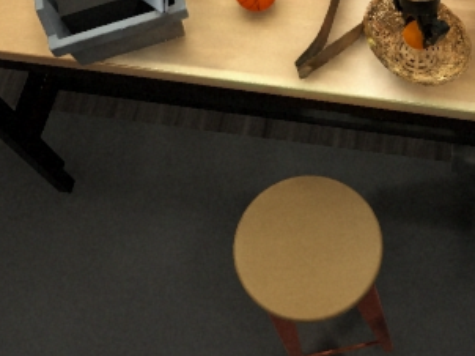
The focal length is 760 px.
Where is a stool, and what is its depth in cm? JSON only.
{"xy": [293, 273], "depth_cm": 164.9}
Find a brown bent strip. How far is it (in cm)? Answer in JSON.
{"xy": [318, 57], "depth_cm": 150.3}
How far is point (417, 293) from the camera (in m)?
2.282
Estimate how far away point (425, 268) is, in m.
2.313
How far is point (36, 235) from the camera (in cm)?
254.8
